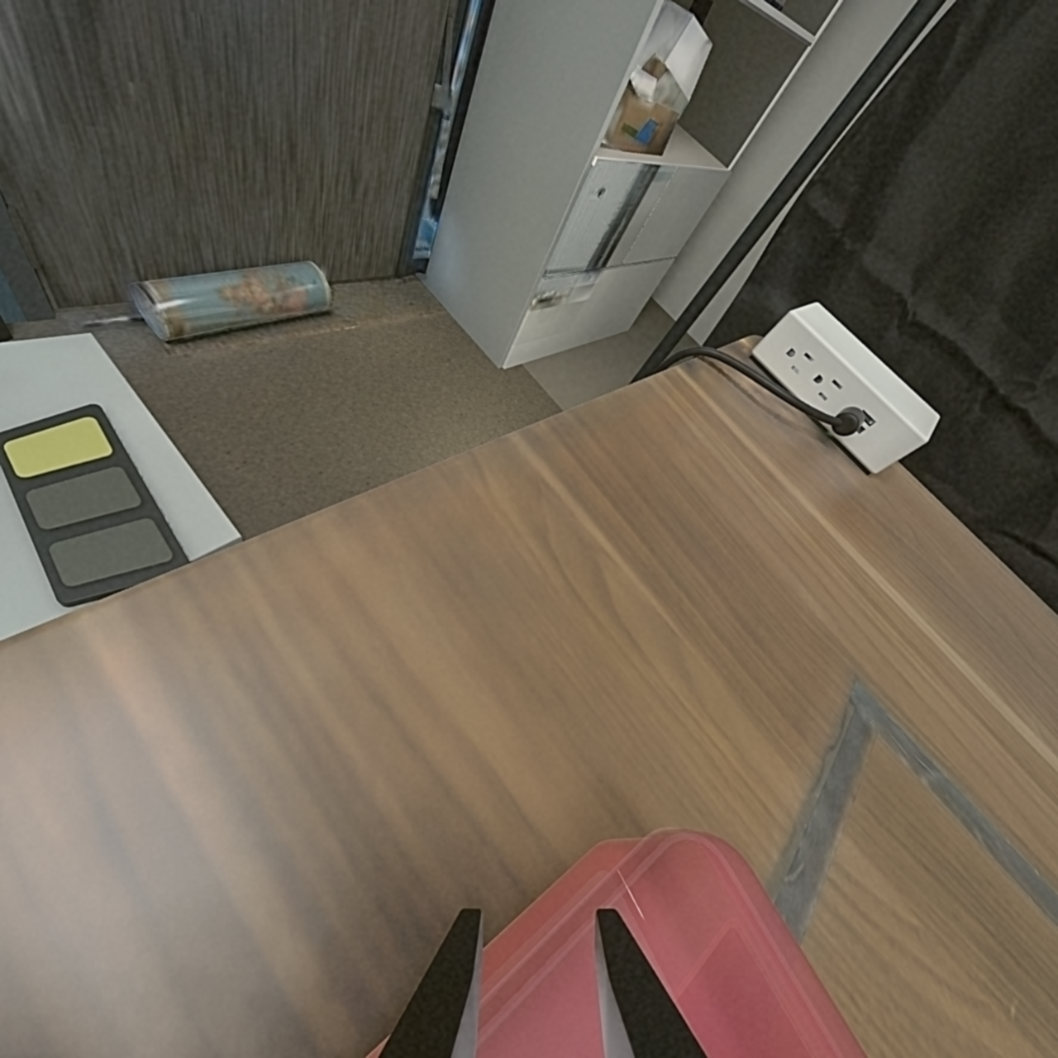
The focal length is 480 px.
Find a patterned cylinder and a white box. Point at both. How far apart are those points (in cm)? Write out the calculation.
Patterned cylinder: pixel (216, 302), depth ≈ 118.8 cm
White box: pixel (863, 384), depth ≈ 35.7 cm
Gap across the image ≈ 112.9 cm
Depth gap = 118.8 - 35.7 = 83.1 cm
Total distance = sqrt(gap across the image^2 + depth gap^2) = sqrt(112.9^2 + 83.1^2) = 140.2 cm
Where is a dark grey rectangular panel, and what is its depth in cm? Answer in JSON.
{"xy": [46, 470], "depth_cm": 63.7}
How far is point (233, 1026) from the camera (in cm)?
10.8
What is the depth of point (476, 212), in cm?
143.5
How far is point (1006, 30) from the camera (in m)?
0.35
